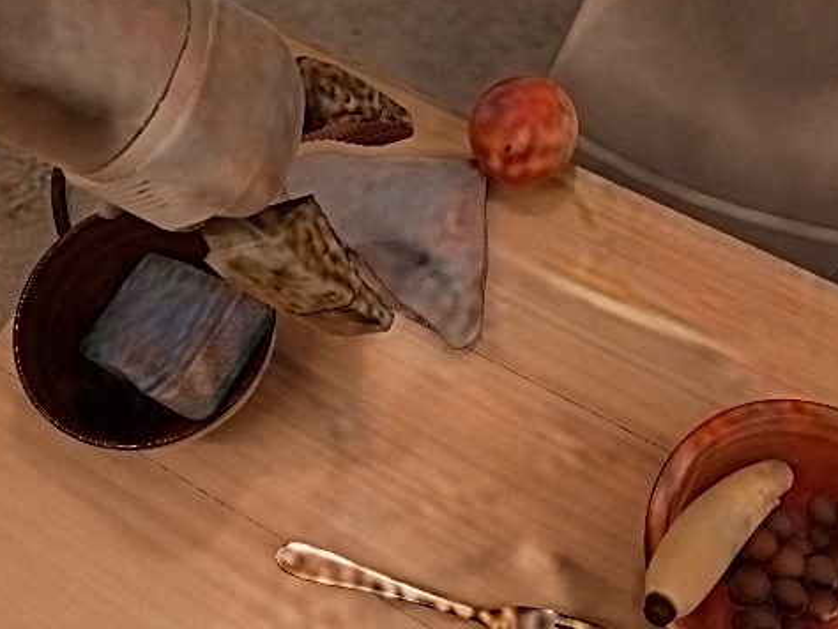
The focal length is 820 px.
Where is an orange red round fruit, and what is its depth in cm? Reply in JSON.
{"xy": [515, 129], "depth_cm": 50.9}
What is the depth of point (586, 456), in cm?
49.1
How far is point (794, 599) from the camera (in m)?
0.397
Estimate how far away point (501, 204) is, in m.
0.557
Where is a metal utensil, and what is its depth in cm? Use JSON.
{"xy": [527, 617], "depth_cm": 45.3}
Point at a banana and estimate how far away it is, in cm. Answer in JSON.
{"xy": [754, 495], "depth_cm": 42.5}
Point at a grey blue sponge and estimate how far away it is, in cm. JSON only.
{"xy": [174, 331], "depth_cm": 43.4}
